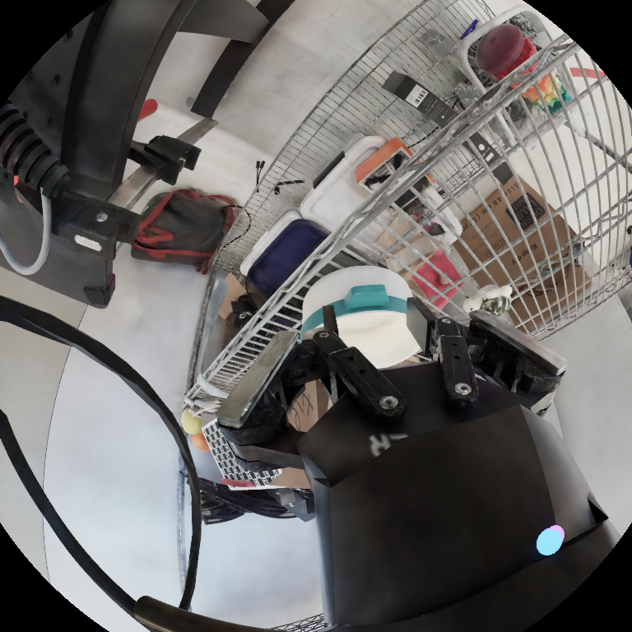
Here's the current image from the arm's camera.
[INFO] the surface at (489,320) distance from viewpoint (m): 0.11
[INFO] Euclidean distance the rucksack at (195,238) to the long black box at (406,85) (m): 0.85
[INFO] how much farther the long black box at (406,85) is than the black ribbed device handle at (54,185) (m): 0.33
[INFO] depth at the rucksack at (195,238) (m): 0.88
